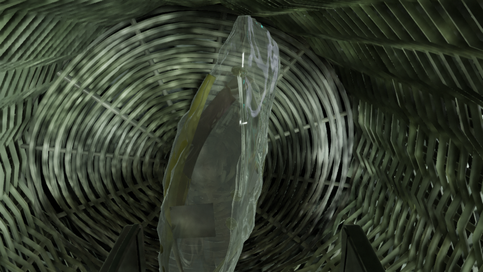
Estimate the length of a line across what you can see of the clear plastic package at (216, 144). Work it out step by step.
Actual size ≈ 4.8 cm
Edges: (174, 138), (266, 152)
Size in pixels = sqrt((266 - 174)^2 + (152 - 138)^2) = 93 px
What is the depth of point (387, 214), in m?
0.192
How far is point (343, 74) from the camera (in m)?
0.190
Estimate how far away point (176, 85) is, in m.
0.185
